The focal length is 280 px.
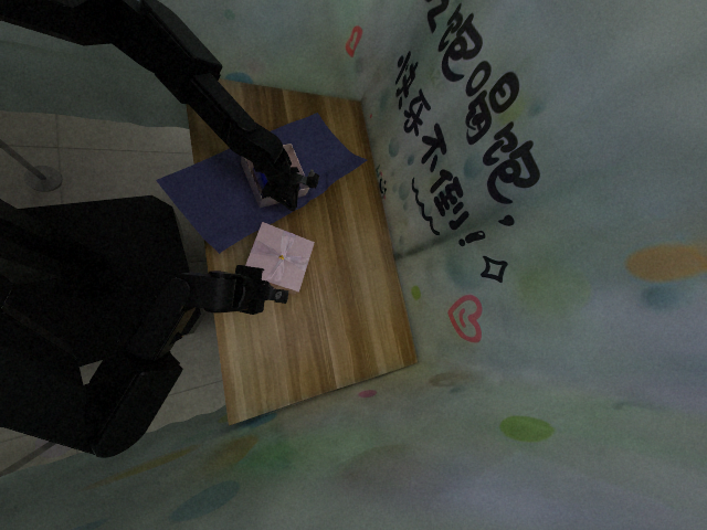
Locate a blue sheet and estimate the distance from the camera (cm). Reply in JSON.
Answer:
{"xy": [222, 213], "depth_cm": 77.8}

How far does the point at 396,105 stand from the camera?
0.861 m

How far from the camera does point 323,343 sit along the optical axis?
2.710 feet

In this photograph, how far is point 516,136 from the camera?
0.532 metres

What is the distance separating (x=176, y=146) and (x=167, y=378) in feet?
4.677

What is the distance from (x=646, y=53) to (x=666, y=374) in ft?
1.489

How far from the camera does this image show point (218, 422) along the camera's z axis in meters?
0.773

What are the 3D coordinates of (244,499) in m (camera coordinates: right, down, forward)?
(-0.155, 0.334, 0.393)

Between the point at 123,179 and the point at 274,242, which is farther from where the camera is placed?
the point at 123,179

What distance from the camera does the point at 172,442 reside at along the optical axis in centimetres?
69.2

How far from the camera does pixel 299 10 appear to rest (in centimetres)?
71.7

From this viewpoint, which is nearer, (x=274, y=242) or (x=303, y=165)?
(x=274, y=242)

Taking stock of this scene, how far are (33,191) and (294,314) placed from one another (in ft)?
4.453

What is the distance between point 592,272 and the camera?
47.8 centimetres

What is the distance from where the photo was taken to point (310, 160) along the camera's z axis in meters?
0.934

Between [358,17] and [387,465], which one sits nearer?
[387,465]

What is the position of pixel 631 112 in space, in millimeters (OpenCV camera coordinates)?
(393, -216, 390)

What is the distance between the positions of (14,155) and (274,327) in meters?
1.236
